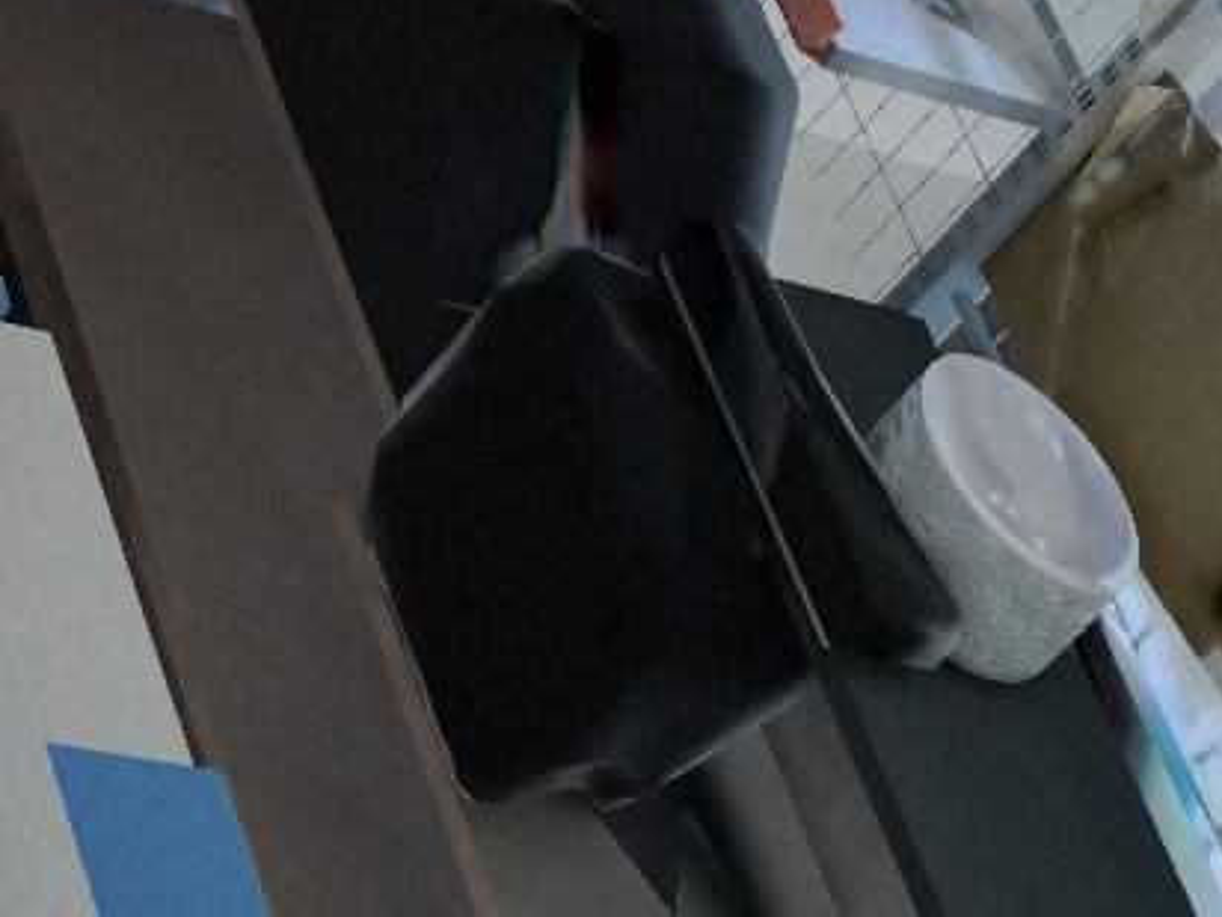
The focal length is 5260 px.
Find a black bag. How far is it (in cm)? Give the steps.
Position in the image: (567, 461)
Edge pixels: (478, 308), (662, 783)
Size in pixels = sqrt((662 - 478)^2 + (783 - 308)^2) = 509 px
Physical size: about 43.0 cm
Distance from the camera = focal length * physical size / size in pixels = 5260 * 43.0 / 509 = 444.4 cm
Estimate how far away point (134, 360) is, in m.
4.964
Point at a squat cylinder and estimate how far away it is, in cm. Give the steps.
Position in the image: (1009, 500)
Edge pixels: (931, 362), (1121, 590)
Size in pixels = sqrt((1121 - 931)^2 + (590 - 362)^2) = 297 px
Physical size: about 24.8 cm
Distance from the camera = focal length * physical size / size in pixels = 5260 * 24.8 / 297 = 439.2 cm
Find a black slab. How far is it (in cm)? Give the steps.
Position in the image: (831, 470)
Edge pixels: (750, 475), (848, 421)
Size in pixels = sqrt((848 - 750)^2 + (475 - 421)^2) = 112 px
Physical size: about 9.5 cm
Distance from the camera = focal length * physical size / size in pixels = 5260 * 9.5 / 112 = 446.2 cm
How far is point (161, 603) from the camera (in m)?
4.766
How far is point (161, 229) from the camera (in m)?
5.134
